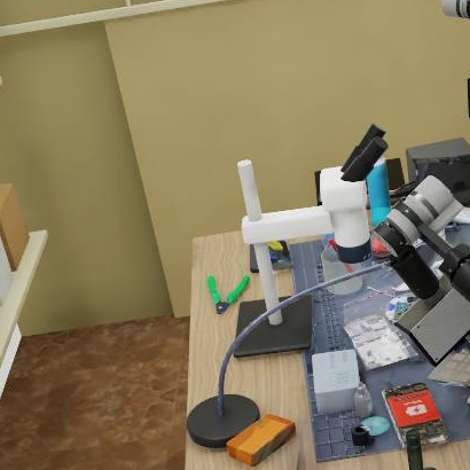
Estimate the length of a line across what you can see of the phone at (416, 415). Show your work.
Physical span ≈ 7.5 cm
Edge pixels: (393, 425), (436, 407)
Span in the image = √((436 − 393)² + (425 − 407)²) = 47 px
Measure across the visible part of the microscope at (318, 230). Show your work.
Physical span ≈ 21.7 cm
Edge pixels: (242, 230), (369, 231)
Span in the image = √((369 − 242)² + (231 − 230)²) = 127 px
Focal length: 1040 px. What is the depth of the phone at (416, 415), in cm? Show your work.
Distance = focal length × physical span ÷ span in the image = 1040 × 7.5 ÷ 47 = 166.0 cm
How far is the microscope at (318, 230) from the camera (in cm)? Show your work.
Distance = focal length × physical span ÷ span in the image = 1040 × 21.7 ÷ 127 = 177.7 cm
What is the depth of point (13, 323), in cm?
249.5
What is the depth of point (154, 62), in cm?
299.4
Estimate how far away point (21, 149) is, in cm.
313.6
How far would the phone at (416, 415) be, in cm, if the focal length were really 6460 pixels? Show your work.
Distance = focal length × physical span ÷ span in the image = 6460 × 7.5 ÷ 47 = 1030.9 cm
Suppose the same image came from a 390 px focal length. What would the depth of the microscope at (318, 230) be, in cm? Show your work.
Distance = focal length × physical span ÷ span in the image = 390 × 21.7 ÷ 127 = 66.6 cm
